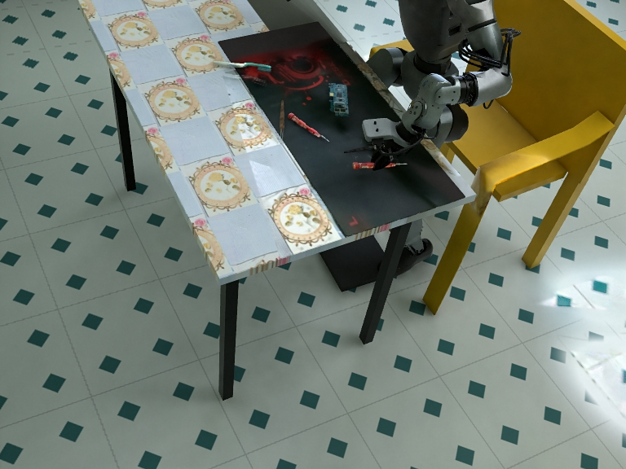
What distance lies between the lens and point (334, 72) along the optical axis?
5.931 feet

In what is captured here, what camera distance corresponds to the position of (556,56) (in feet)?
6.530

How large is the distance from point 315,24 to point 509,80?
669 millimetres

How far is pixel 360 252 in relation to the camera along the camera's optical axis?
7.610ft

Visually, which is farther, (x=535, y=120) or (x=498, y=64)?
(x=535, y=120)

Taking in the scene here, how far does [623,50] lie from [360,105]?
26.79 inches

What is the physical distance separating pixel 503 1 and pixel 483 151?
1.460 ft

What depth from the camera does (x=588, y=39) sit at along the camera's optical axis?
1873 millimetres

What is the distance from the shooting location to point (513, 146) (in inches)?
84.05

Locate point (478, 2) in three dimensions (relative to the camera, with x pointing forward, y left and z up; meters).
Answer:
(1.441, -0.335, 0.468)

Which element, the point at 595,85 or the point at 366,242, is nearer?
the point at 595,85

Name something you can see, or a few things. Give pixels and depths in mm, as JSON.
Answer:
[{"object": "blue circuit board", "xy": [340, 91], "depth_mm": 1759}, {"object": "black desk mat", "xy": [408, 194], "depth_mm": 1562}]

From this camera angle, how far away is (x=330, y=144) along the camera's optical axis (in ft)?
5.369

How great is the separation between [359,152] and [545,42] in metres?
0.756

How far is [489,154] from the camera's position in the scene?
2102 mm

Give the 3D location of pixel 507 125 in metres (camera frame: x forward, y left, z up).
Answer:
(2.195, -0.598, 0.335)

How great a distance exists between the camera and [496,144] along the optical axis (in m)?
2.133

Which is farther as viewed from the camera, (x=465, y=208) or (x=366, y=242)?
(x=366, y=242)
